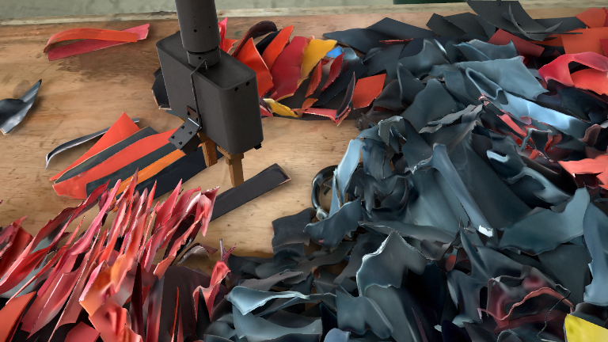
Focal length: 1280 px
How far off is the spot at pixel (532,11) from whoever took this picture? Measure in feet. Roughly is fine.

6 feet or so.

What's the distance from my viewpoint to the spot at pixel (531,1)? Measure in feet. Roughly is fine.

Maybe 6 feet.

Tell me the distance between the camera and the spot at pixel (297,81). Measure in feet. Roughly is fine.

Somewhere near 5 feet.

